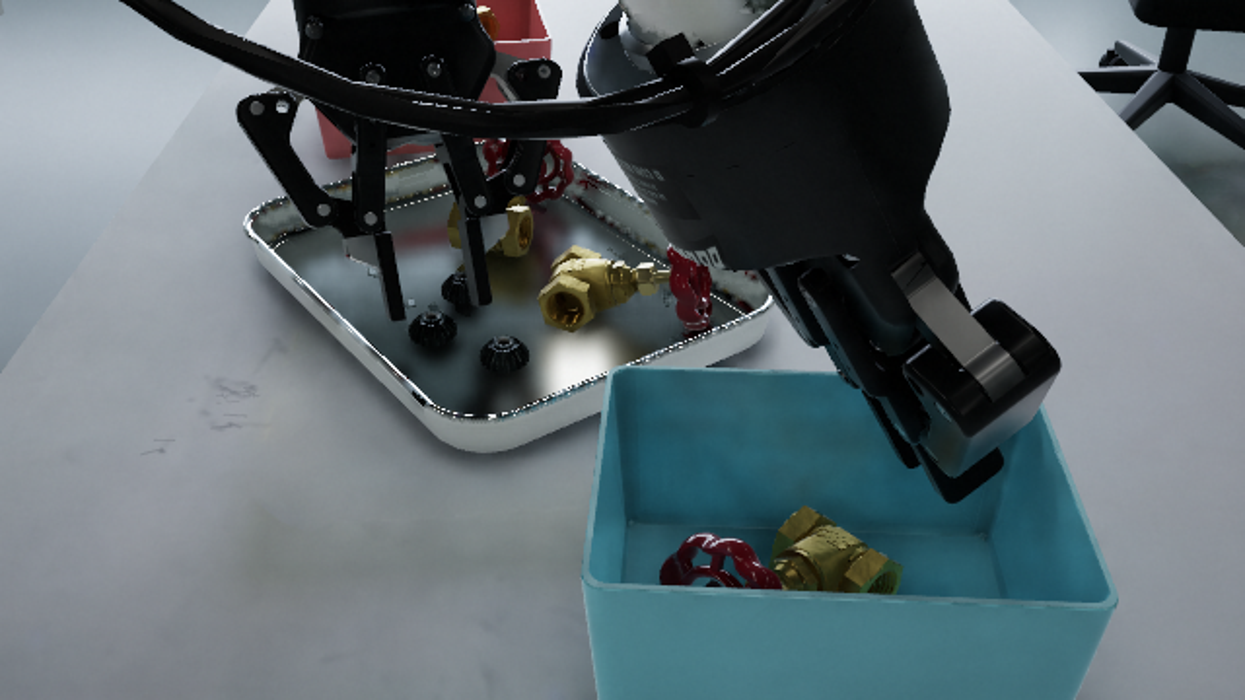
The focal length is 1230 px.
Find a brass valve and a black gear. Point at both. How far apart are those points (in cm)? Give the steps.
Brass valve: at (576, 280), depth: about 53.9 cm
Black gear: at (432, 331), depth: about 53.4 cm
Offset across the image: about 6.6 cm
Depth offset = 53.9 - 53.4 = 0.5 cm
Total distance = sqrt(offset across the image^2 + depth offset^2) = sqrt(6.6^2 + 0.5^2) = 6.6 cm
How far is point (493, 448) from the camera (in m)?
0.472
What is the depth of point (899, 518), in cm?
43.2
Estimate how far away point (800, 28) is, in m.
0.202
